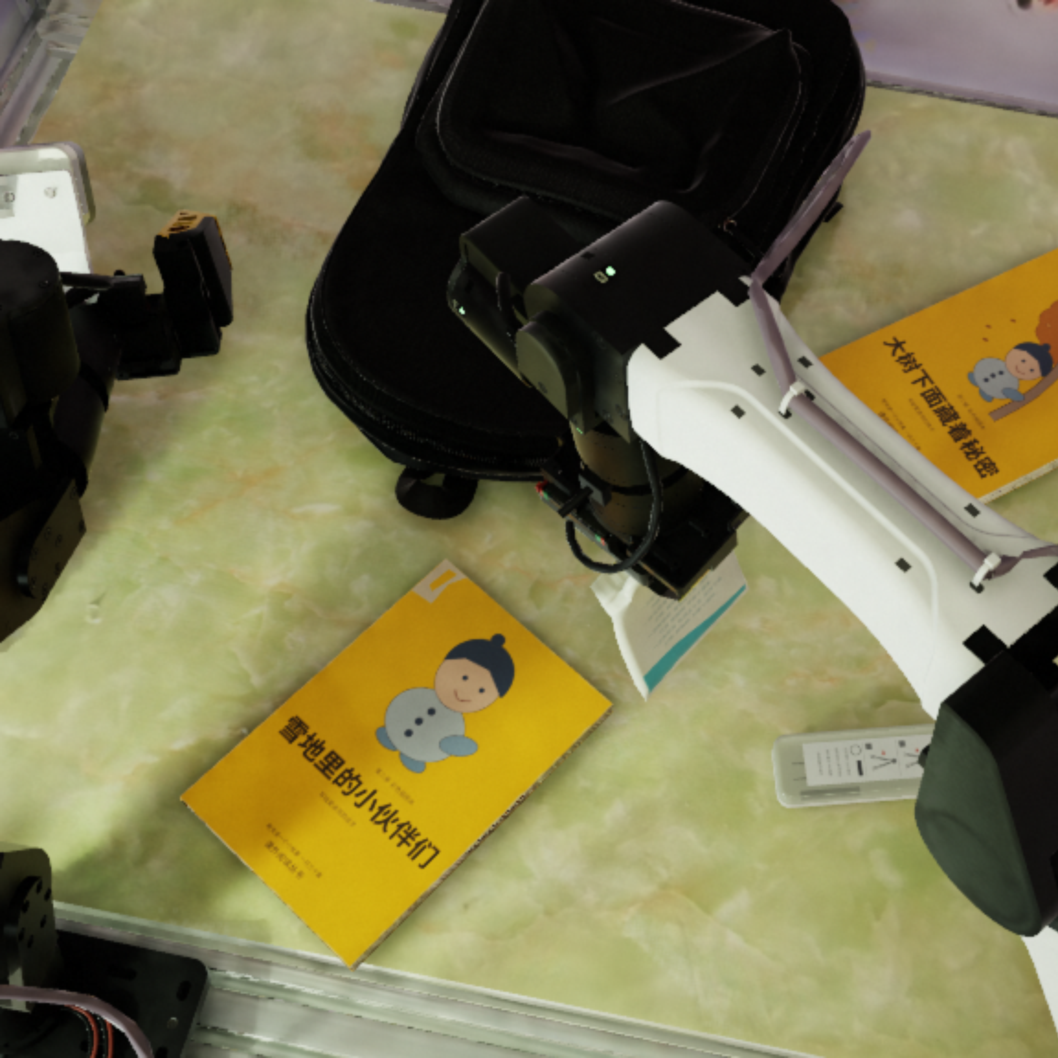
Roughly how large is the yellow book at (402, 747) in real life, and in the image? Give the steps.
Physical span ≈ 21.0 cm
Edge pixels: (265, 885), (524, 626)
Apparent span = sqrt((524 - 265)^2 + (885 - 626)^2) = 366 px
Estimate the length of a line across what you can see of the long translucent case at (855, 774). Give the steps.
Physical span ≈ 4.3 cm
Edge pixels: (852, 729), (857, 802)
Apparent span = sqrt((857 - 852)^2 + (802 - 729)^2) = 73 px
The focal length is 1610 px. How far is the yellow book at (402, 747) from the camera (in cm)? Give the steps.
Depth = focal length * physical span / apparent span = 1610 * 21.0 / 366 = 92.4 cm
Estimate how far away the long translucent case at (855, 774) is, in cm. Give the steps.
Depth = focal length * physical span / apparent span = 1610 * 4.3 / 73 = 94.8 cm
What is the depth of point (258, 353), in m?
1.078
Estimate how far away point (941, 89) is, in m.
1.224
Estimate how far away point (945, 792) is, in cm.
56.4
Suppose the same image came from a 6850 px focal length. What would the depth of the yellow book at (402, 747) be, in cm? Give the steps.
Depth = focal length * physical span / apparent span = 6850 * 21.0 / 366 = 393.0 cm
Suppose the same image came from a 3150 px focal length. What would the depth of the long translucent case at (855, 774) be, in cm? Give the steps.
Depth = focal length * physical span / apparent span = 3150 * 4.3 / 73 = 185.5 cm
